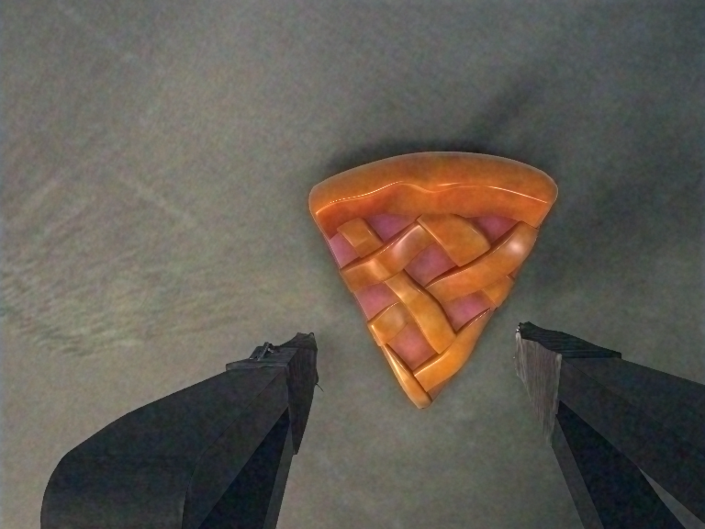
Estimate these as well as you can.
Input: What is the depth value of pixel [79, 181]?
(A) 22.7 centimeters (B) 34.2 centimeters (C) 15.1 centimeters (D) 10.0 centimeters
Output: C
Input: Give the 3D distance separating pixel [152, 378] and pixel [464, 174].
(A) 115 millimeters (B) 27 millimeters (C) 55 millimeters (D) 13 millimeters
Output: A
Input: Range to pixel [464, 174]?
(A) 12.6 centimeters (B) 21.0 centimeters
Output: A
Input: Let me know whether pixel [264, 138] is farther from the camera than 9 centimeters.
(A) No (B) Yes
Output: B
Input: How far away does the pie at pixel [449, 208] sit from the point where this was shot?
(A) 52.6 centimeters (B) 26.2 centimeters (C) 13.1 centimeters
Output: C
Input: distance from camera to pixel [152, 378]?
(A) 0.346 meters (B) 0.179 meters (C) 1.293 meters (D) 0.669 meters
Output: B
